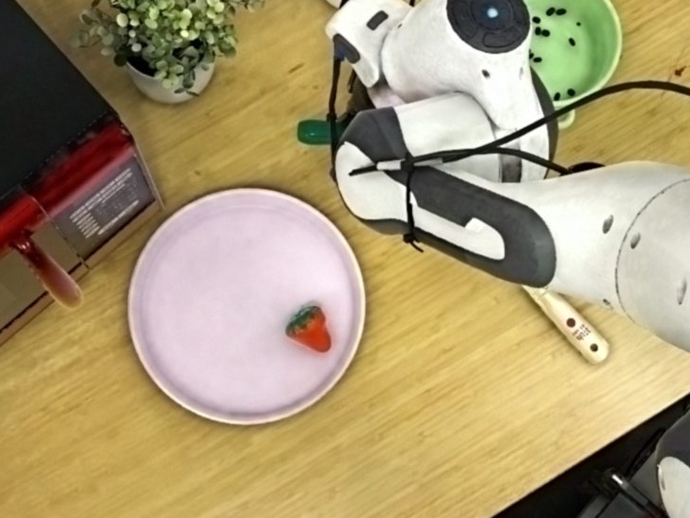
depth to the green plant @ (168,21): 1.38 m
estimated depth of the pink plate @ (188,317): 1.51 m
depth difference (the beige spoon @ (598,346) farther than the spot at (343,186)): 0.37 m
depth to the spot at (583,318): 1.51 m
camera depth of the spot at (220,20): 1.37 m
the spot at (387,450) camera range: 1.49 m
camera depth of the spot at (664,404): 1.51 m
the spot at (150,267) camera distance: 1.51 m
